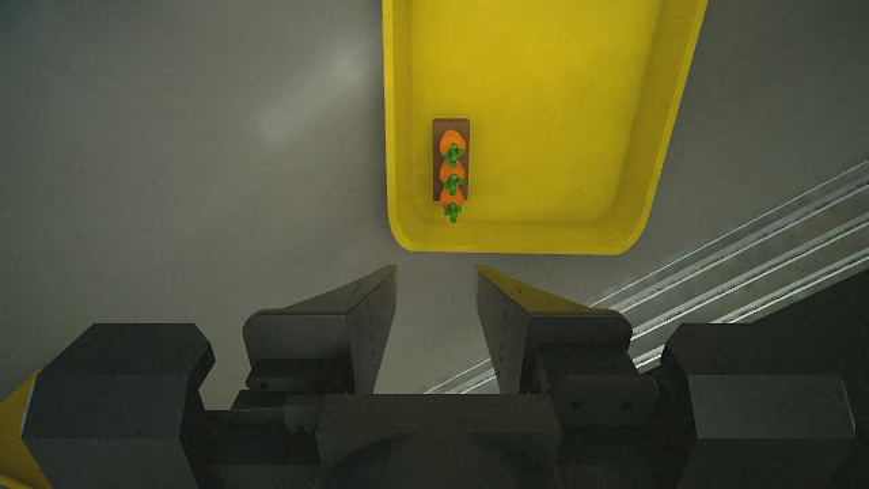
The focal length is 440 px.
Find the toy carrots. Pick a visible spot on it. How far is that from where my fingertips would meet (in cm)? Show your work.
Where the fingertips would meet: pixel (436, 272), depth ~ 19.1 cm
Toy carrots: pixel (454, 140), depth ~ 23.5 cm
Forward = object depth - fingertip depth = 23.5 - 19.1 = 4.4 cm
Right of the fingertips ~ 1.0 cm
Down from the fingertips ~ -6.7 cm
Distance = sqrt(forward**2 + right**2 + down**2) = sqrt(4.4**2 + 1.0**2 + (-6.7)**2) = 8.1 cm
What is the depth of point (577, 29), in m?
0.24
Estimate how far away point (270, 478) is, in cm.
10.8
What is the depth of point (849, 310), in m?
1.28
